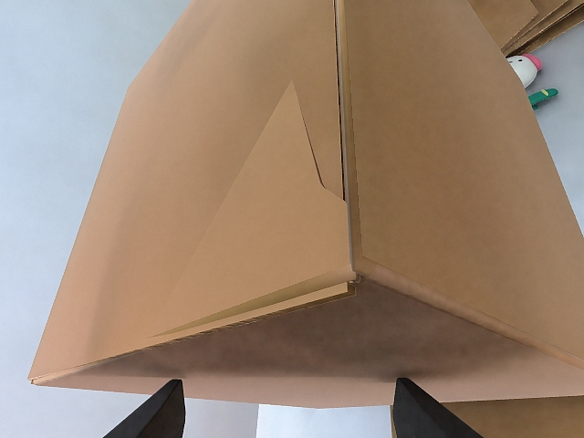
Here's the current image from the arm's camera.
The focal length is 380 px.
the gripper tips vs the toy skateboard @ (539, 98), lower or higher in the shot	lower
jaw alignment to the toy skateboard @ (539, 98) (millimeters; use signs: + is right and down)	(266, -71)
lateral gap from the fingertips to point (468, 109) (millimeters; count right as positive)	46
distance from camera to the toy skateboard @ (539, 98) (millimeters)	392
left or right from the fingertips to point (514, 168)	right
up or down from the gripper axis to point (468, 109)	up
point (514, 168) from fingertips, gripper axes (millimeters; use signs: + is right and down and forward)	(66, -60, 24)
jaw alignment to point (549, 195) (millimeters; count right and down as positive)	(95, -45)
